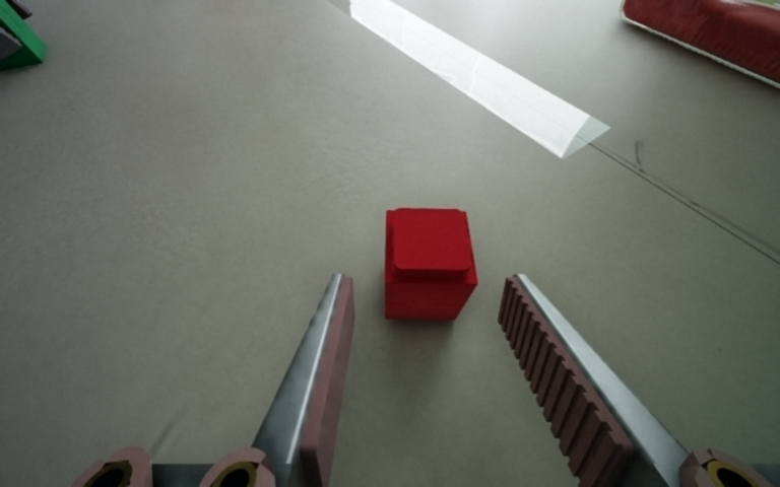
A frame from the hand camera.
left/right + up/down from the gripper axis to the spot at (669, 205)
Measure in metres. right 0.147 metres; up 0.011 metres
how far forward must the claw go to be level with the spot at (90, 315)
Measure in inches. 0.6 inches
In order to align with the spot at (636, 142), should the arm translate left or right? right
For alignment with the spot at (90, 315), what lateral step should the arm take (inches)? left 5.9 inches
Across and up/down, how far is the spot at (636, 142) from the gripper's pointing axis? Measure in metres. right 0.151 metres; up 0.039 metres
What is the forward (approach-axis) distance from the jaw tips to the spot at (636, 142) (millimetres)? 115 millimetres
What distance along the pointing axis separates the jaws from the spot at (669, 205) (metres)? 0.070 metres
